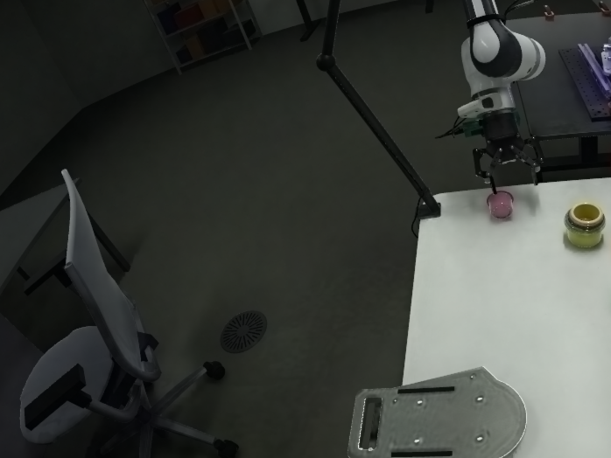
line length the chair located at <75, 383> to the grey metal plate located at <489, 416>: 99.8 centimeters
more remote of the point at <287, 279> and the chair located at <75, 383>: the point at <287, 279>
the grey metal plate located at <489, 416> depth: 65.8 centimeters
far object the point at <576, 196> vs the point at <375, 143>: the point at <375, 143>
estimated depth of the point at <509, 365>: 72.8 centimeters
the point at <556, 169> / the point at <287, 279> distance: 123.3 centimeters
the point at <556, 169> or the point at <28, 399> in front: the point at <28, 399>
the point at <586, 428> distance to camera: 59.1 centimeters
